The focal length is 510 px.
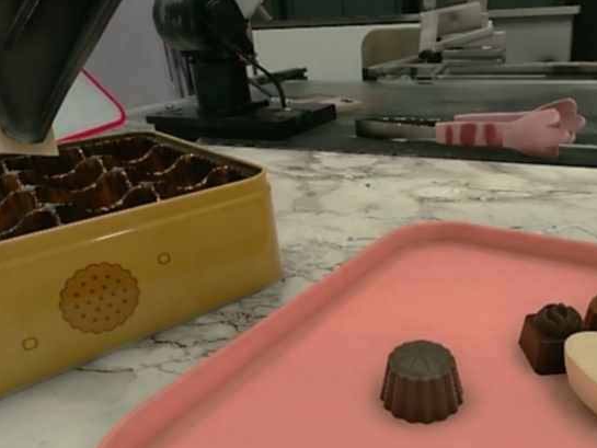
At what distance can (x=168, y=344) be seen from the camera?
0.758 ft

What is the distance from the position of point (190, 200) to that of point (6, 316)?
78 mm

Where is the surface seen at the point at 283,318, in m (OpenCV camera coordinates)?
(-0.005, 0.039, 0.214)

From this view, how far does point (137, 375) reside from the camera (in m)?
0.213

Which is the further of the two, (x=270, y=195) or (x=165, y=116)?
(x=165, y=116)

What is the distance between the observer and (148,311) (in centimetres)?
23.3

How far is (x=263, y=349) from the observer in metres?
0.205

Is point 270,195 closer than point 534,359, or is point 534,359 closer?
point 534,359

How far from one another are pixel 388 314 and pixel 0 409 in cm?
15.0

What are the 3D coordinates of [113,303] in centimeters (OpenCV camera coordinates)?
(-7.4, 3.3, 22.4)

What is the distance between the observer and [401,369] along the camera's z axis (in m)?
0.161

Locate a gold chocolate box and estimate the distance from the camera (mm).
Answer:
[226, 241], 246 mm

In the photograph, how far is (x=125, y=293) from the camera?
0.741 ft

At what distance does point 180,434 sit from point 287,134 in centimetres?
45.5

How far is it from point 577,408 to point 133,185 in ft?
0.784

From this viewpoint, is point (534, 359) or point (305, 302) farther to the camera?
point (305, 302)

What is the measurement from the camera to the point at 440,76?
1047 mm

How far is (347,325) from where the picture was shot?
21.9 centimetres
